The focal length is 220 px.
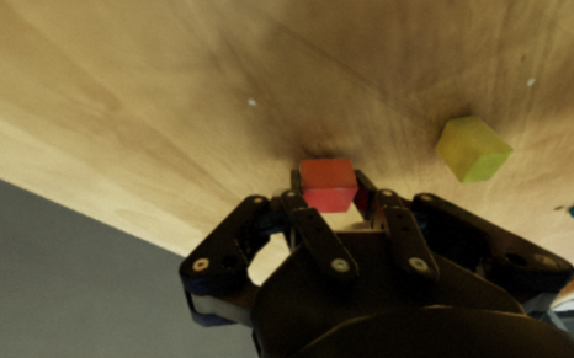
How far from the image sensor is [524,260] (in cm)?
7.9

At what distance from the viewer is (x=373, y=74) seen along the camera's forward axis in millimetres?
128

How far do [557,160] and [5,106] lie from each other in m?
0.413

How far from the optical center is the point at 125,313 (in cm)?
46.2

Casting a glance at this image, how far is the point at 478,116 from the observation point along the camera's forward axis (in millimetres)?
154

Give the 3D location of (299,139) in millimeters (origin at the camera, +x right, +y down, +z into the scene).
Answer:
(9, -29, 161)

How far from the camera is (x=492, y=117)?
6.14 inches

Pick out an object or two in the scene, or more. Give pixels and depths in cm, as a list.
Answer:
- yellow block (469, 161): 13.9 cm
- red block (330, 185): 14.7 cm

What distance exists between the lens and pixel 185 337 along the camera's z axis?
0.576 m

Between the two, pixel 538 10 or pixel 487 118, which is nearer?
pixel 538 10

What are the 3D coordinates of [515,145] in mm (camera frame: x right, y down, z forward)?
(182, -27, 178)

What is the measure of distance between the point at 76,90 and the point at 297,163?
0.147 meters

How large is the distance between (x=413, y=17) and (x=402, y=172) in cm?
12.1

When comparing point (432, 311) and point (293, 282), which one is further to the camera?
point (293, 282)

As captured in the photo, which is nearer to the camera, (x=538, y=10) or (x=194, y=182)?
(x=538, y=10)

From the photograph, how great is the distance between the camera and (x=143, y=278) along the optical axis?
517 mm

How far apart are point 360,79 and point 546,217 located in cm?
32.4

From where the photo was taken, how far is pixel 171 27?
4.09 inches
